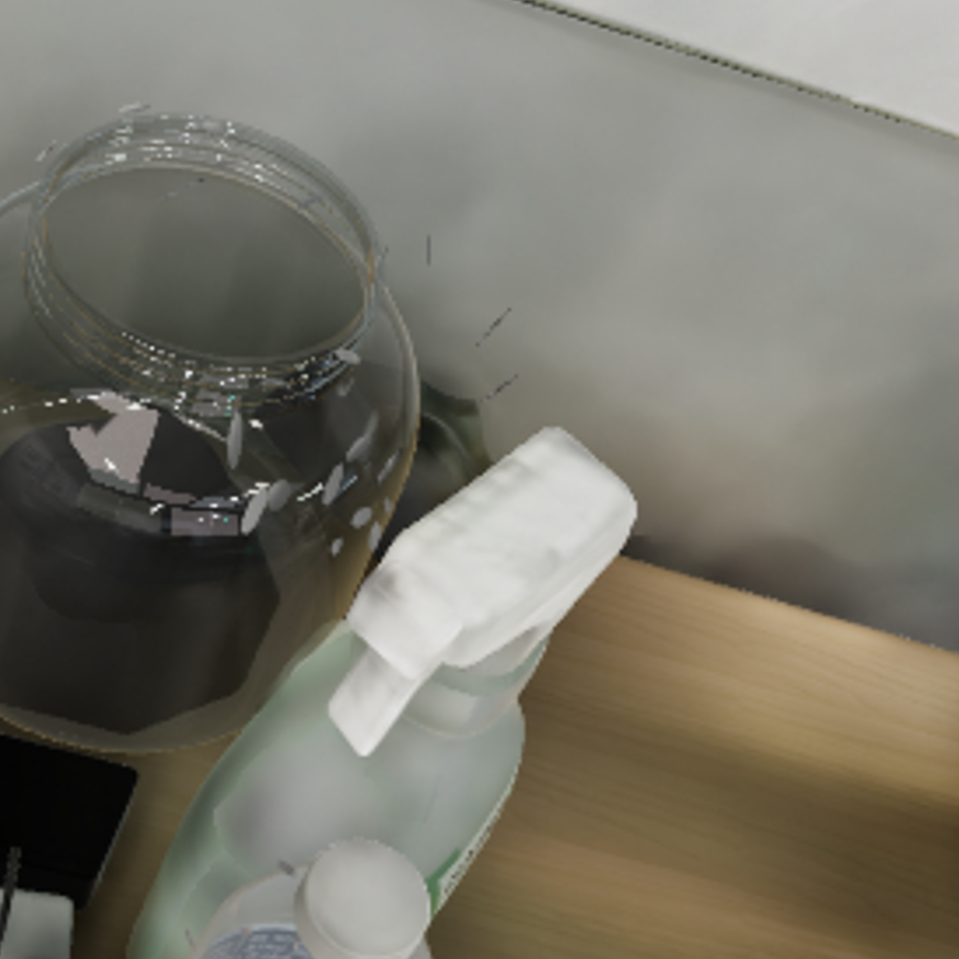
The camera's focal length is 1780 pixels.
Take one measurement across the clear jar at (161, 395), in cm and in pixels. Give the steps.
Real span ≈ 22.2 cm
Opposite edges: (116, 752), (198, 116)
Span in pixels = √((198 − 116)² + (752 − 116)²) = 641 px
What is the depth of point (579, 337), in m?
0.720
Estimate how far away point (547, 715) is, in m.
0.711
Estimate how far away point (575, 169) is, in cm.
65.8
